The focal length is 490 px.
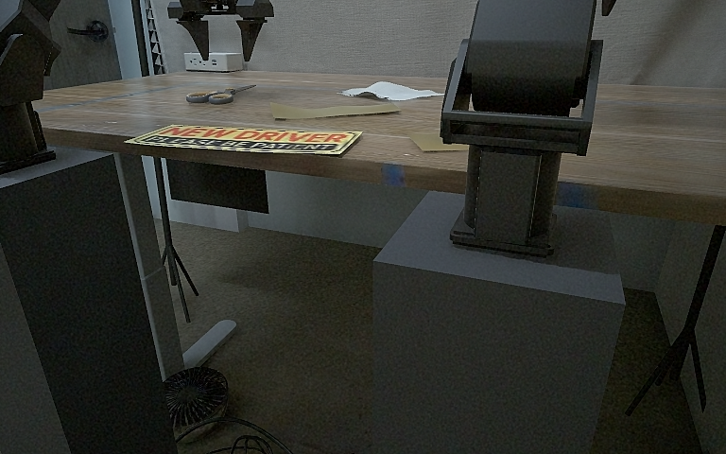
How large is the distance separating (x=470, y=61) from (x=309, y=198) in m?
2.08

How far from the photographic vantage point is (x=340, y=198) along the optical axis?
2283 millimetres

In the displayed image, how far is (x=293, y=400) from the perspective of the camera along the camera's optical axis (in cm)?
138.8

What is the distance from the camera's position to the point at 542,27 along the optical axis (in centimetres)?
28.3

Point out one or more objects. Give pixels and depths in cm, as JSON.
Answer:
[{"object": "white tissue", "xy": [385, 91], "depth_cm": 94.0}, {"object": "gold rectangular sheet", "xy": [355, 110], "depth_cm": 74.6}, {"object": "grey scissors", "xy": [202, 98], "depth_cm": 83.1}, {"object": "small white box", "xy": [196, 60], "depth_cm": 131.7}, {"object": "yellow new driver sticker", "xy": [245, 142], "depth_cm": 57.3}]

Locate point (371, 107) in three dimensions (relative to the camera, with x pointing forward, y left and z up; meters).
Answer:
(0.761, -0.014, 0.187)

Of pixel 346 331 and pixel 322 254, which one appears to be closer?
pixel 346 331

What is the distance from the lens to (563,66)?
27.6 centimetres

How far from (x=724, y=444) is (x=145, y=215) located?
147.6 cm

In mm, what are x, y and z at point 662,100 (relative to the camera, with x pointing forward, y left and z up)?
(833, -513, 216)

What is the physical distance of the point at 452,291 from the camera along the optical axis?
0.944 ft

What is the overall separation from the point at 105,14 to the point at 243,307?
1386 millimetres

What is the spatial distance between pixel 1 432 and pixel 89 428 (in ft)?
0.42

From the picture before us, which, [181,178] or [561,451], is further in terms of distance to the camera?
[181,178]

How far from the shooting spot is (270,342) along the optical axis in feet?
5.36

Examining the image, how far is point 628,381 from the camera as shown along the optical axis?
4.754 feet

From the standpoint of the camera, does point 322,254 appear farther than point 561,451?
Yes

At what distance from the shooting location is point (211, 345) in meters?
1.57
